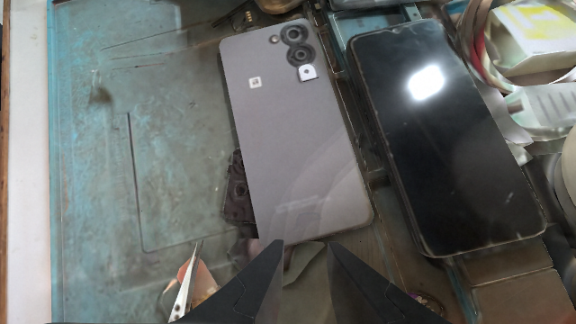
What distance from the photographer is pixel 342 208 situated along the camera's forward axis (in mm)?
151

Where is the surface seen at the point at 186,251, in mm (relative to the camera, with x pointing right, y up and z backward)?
(-66, -58, -158)

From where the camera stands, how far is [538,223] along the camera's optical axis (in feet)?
0.431

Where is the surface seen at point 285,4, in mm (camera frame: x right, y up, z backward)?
(-2, 123, -189)

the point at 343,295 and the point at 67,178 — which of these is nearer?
the point at 343,295

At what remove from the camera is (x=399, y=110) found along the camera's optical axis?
15.3cm

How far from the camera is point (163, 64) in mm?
192

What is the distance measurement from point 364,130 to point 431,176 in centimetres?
5.2

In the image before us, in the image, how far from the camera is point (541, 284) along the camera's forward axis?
0.133 m

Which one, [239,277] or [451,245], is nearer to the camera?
[239,277]

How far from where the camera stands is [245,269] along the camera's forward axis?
0.241 ft

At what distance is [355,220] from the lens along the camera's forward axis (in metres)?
0.148

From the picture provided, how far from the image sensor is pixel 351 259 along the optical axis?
8.3 centimetres

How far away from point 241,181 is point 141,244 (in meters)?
0.078

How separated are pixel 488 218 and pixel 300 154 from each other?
112 millimetres

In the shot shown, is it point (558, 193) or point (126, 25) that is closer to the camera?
point (558, 193)

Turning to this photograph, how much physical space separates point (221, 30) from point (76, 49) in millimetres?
123
